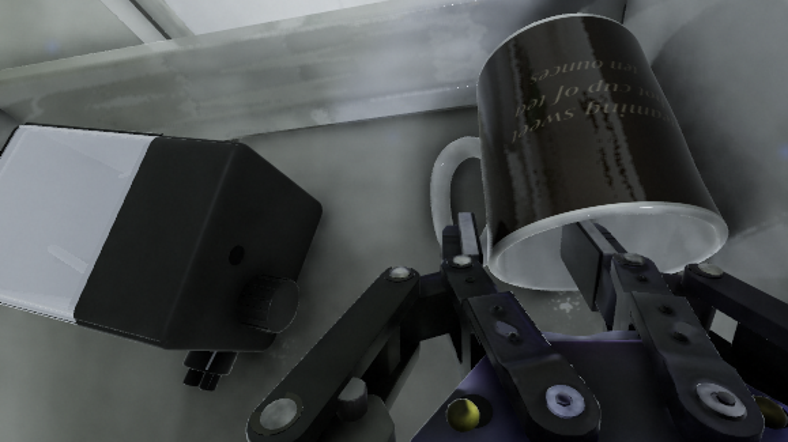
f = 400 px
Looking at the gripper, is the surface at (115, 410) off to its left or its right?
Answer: left
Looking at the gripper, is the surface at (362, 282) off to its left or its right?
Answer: left
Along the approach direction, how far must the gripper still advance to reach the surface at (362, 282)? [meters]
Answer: 0.040
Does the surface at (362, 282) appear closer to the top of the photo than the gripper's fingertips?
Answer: no
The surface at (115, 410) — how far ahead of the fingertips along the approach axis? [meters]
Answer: 0.009
